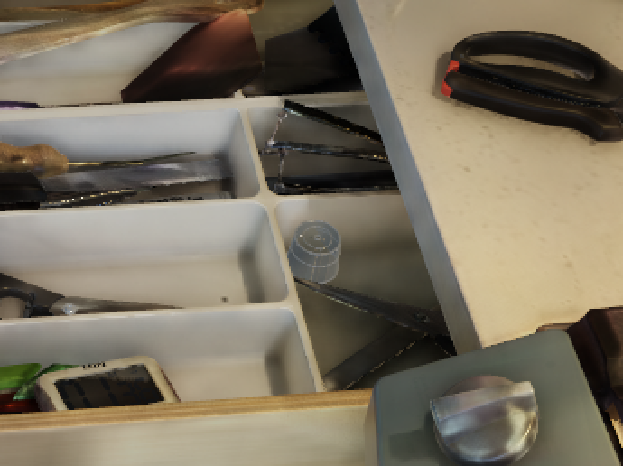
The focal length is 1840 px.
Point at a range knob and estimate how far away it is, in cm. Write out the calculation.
Position in the image: (477, 436)
Edge pixels: (433, 431), (539, 413)
Apparent size = √((539 − 433)² + (431 − 413)²) = 108 px
Physical size ≈ 5.5 cm
Depth = focal length × physical size / apparent size = 1840 × 5.5 / 108 = 93.7 cm
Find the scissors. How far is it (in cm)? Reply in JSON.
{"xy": [595, 111], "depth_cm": 114.4}
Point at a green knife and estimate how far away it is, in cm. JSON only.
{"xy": [2, 374], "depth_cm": 116.7}
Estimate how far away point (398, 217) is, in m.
1.268
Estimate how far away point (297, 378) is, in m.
1.164
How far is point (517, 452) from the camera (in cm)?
93.7
